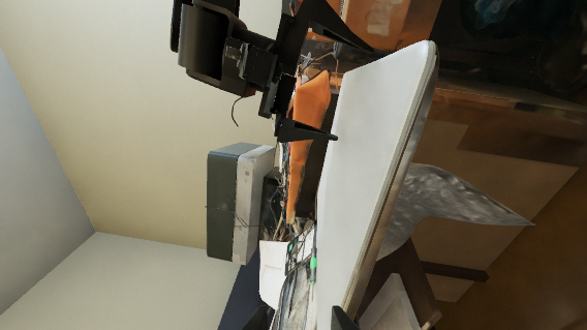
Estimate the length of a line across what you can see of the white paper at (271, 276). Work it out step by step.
Physical span ≈ 20.9 cm
Endpoints: (269, 305), (274, 242)
Span in pixels = sqrt((274 - 269)^2 + (305 - 242)^2) = 63 px
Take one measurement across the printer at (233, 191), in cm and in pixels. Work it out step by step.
Physical span ≈ 52.6 cm
Endpoints: (219, 259), (244, 142)
Span in pixels = sqrt((244 - 219)^2 + (259 - 142)^2) = 120 px
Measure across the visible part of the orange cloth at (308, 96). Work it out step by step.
Physical span ≈ 8.1 cm
Endpoints: (294, 95), (330, 99)
Span in pixels = sqrt((330 - 294)^2 + (99 - 95)^2) = 36 px
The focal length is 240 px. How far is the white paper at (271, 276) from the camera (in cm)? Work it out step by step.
Depth = focal length * physical span / span in pixels = 240 * 20.9 / 63 = 79.6 cm
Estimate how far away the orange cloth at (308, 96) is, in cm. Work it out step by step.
Depth = focal length * physical span / span in pixels = 240 * 8.1 / 36 = 54.0 cm
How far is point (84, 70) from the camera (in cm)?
138.3
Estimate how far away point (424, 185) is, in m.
0.212
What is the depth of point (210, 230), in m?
0.980
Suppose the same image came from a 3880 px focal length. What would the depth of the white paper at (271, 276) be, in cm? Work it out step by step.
Depth = focal length * physical span / span in pixels = 3880 * 20.9 / 63 = 1287.2 cm
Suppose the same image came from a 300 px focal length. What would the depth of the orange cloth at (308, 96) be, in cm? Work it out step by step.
Depth = focal length * physical span / span in pixels = 300 * 8.1 / 36 = 67.5 cm
